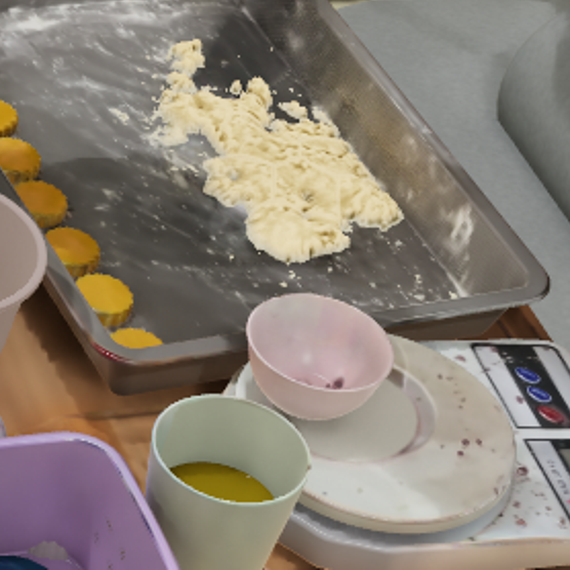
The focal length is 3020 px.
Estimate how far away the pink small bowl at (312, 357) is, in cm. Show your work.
Actual size ≈ 8.4 cm
Edge pixels: (250, 356), (393, 356)
Size in pixels = 393 - 250 = 143 px
Depth = focal length × actual size / size in pixels = 3020 × 8.4 / 143 = 177.4 cm
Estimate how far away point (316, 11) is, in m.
2.035
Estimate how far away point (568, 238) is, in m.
2.125
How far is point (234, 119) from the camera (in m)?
1.964
